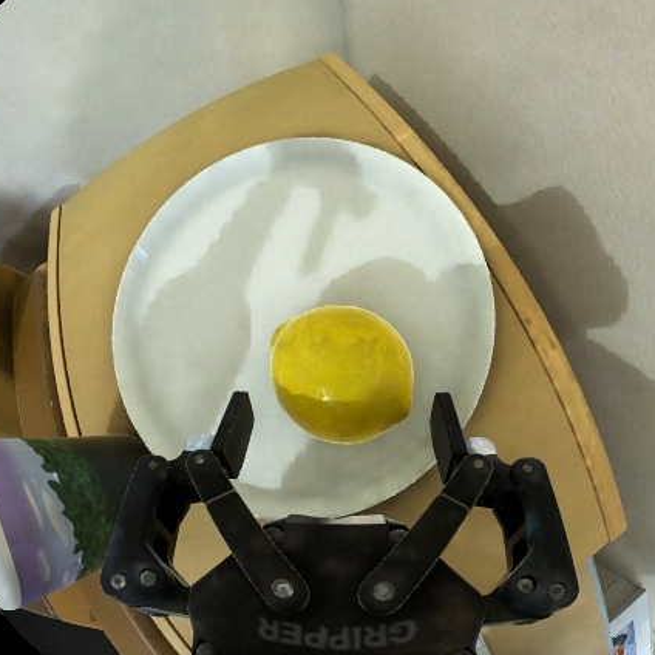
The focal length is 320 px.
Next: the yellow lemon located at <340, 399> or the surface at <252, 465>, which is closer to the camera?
the yellow lemon located at <340, 399>
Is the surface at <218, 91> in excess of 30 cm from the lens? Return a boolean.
true
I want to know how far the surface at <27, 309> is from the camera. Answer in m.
roughly 0.313 m
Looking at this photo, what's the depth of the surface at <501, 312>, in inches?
roughly 7.4 in
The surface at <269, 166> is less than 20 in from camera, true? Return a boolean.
true
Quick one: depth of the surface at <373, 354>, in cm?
roughly 12.7 cm
